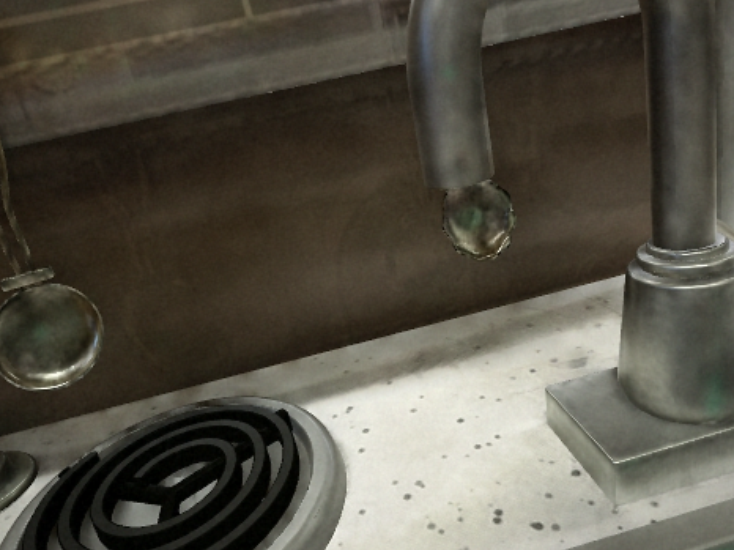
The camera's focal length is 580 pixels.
The photo places the spot at pixel (289,152) at a depth of 11.6 inches.
The camera is separated from the hanging utensil at (22,331) by 9.6 inches.
The estimated depth of the spot at pixel (265,286) from the camera is 12.5 inches.
The depth of the spot at pixel (7,345) is 9.5 inches.
The estimated depth of the spot at pixel (433,287) from the camera is 13.2 inches.
Measured point to point, the spot at pixel (303,43) and the hanging utensil at (22,331) are 6.8 inches apart.
The spot at pixel (303,43) has a depth from the camera of 10.1 inches.
The estimated depth of the spot at pixel (62,535) from the camera is 8.3 inches.
